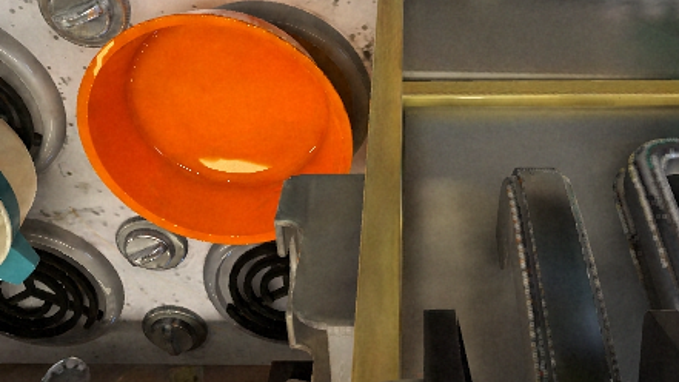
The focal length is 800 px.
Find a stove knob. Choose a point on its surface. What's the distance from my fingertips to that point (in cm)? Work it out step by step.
Where the fingertips would meet: at (545, 343), depth ≈ 16.8 cm
Stove knob: at (76, 19), depth ≈ 45.9 cm
Ahead = object depth - fingertip depth = 45.9 - 16.8 = 29.1 cm
Right of the fingertips ≈ -21.5 cm
Down from the fingertips ≈ -14.5 cm
Total distance = √(ahead² + right² + down²) = √(29.1² + (-21.5)² + (-14.5)²) = 39.0 cm
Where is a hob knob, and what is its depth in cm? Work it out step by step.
Location: (162, 335)
Edges: (154, 322), (190, 346)
Apparent size = √((190 - 154)² + (346 - 322)²) = 43 px
True size ≈ 3.6 cm
Depth = focal length · true size / apparent size = 800 · 3.6 / 43 = 67.0 cm
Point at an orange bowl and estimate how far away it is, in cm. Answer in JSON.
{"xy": [174, 102], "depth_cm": 49.4}
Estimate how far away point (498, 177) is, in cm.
27.0
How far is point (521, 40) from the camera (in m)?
0.339
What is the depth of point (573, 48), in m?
0.333
